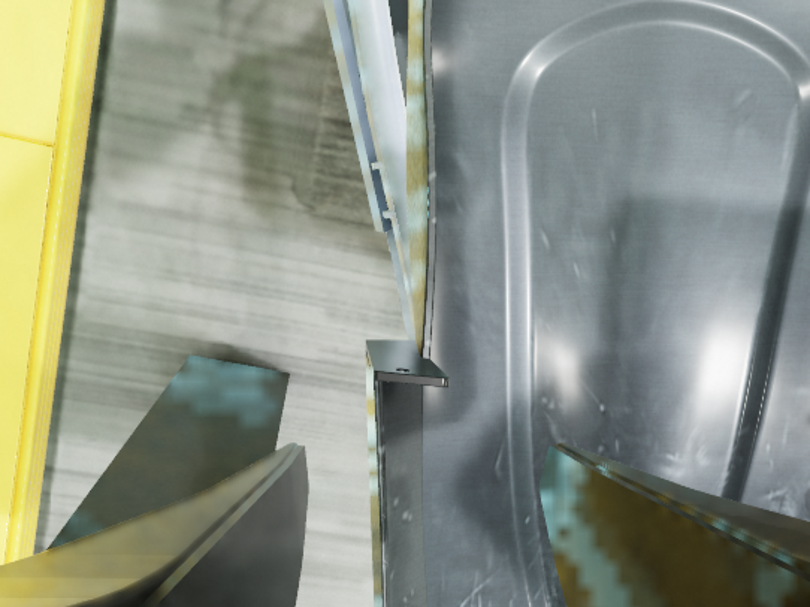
end effector tip to point (620, 402) distance (millimetres): 93
lateral correction for point (535, 223): right
point (368, 341) separation from fingertips (millimetres): 55
